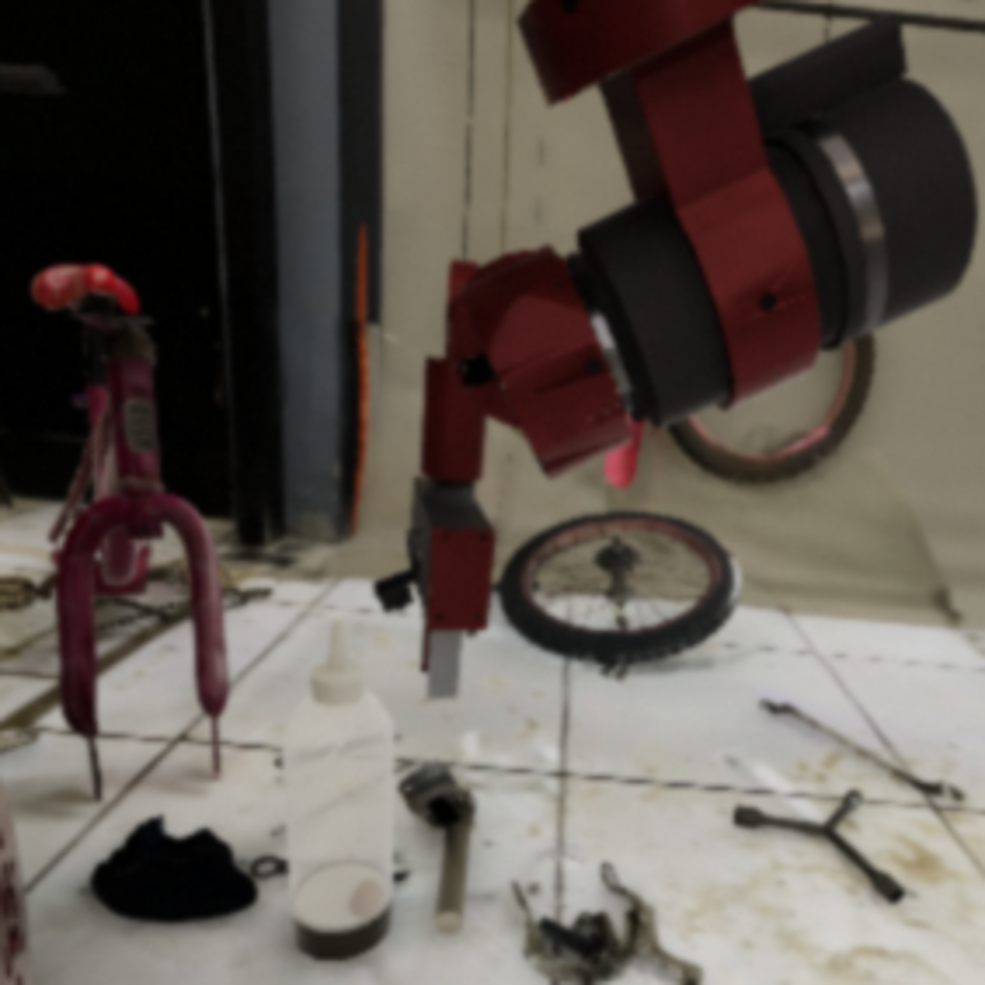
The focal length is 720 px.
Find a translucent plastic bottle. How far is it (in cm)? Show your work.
Position in the image: (335, 850)
Opposite edges: (285, 826), (393, 826)
Size in the image = 393 - 285 = 108 px
Real size: about 7.0 cm
Distance = focal length * real size / size in the image = 720 * 7.0 / 108 = 46.7 cm
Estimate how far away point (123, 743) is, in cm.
74.6
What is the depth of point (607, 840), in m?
0.678
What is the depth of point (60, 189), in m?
1.336
